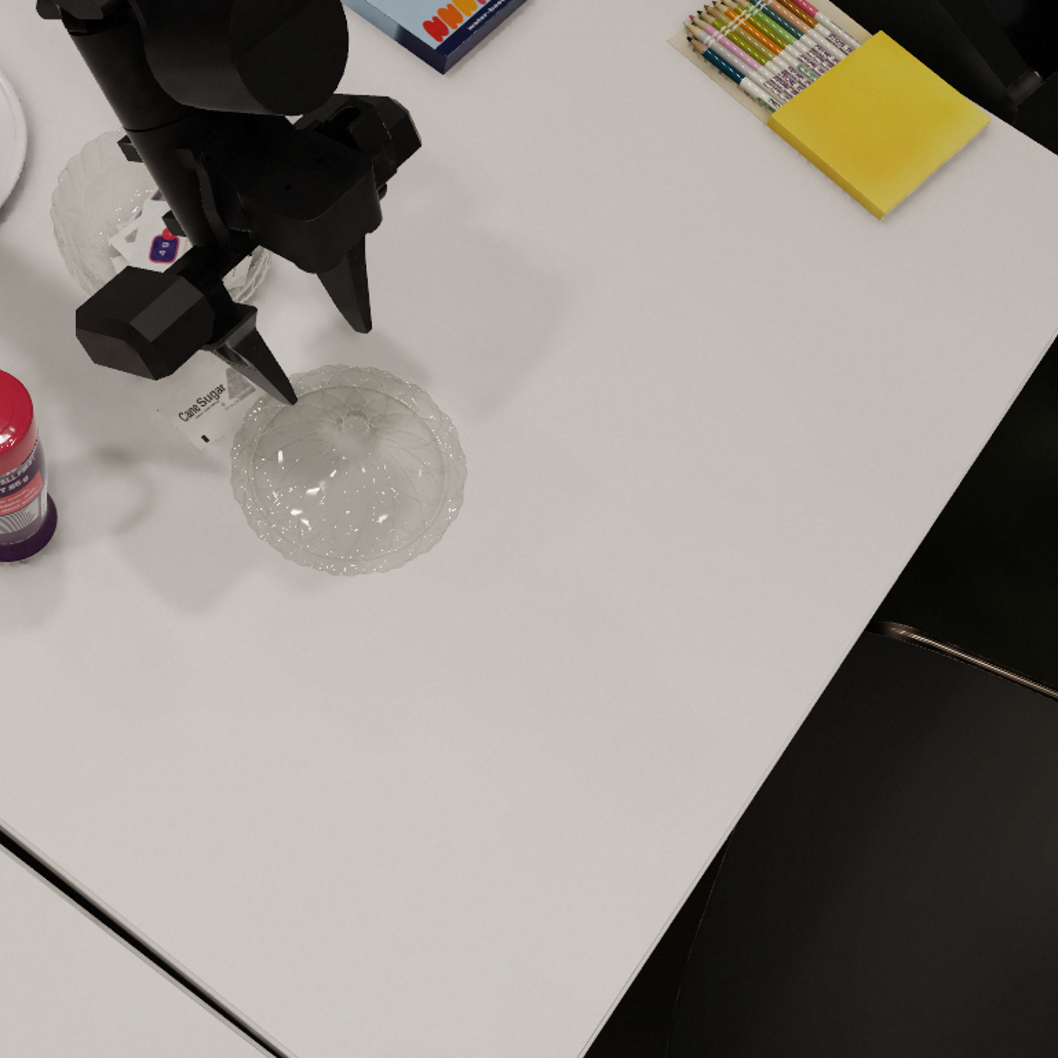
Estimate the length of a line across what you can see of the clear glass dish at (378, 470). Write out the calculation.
True span ≈ 12.9 cm
Endpoints: (231, 470), (467, 470)
Span in the image = 467 - 231 = 236 px
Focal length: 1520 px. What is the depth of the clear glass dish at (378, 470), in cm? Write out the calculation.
Depth = focal length · true span / span in the image = 1520 · 12.9 / 236 = 83.1 cm
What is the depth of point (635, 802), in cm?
78.3
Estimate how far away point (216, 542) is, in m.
0.811
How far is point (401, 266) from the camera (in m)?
0.904
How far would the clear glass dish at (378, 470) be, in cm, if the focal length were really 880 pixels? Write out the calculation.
Depth = focal length · true span / span in the image = 880 · 12.9 / 236 = 48.1 cm
